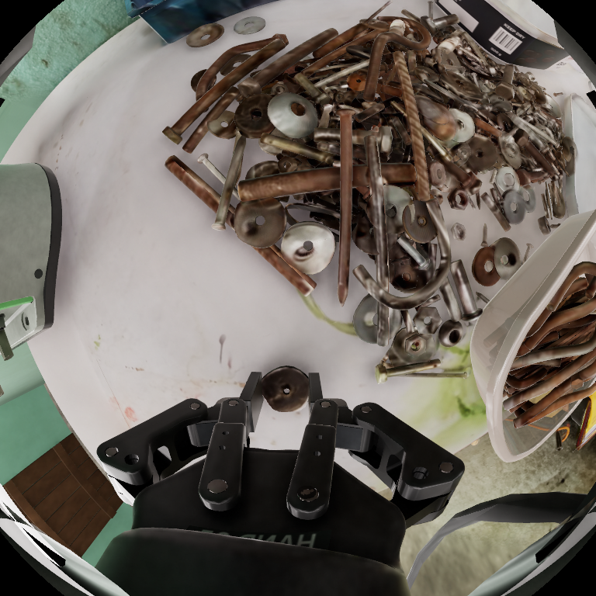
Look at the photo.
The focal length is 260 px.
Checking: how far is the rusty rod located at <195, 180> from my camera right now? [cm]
That's 14 cm.

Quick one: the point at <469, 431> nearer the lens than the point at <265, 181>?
nope

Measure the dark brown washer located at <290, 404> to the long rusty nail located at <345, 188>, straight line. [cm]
Straight line: 13 cm.

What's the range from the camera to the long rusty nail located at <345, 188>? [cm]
Somewhere near 13 cm.

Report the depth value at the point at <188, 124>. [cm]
14 cm.

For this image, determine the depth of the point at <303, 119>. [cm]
It's 13 cm away.

